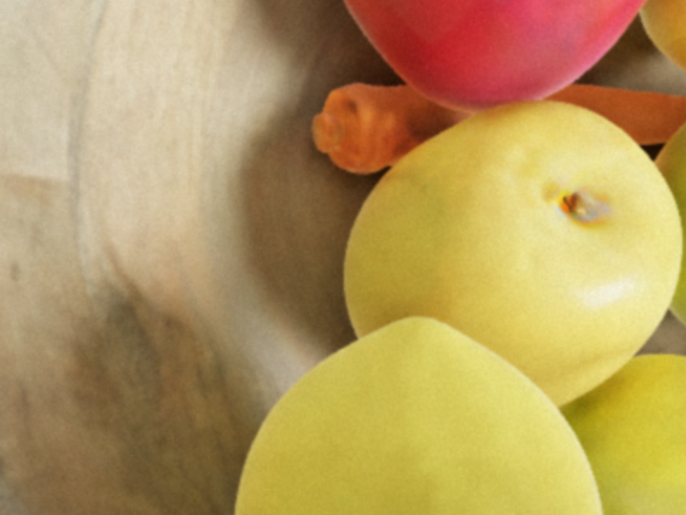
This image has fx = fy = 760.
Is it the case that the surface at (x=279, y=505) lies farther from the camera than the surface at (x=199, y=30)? Nope.
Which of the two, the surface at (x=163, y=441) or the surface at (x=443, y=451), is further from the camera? The surface at (x=163, y=441).
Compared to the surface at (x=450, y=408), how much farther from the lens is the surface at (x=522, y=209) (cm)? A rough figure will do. 4 centimetres.
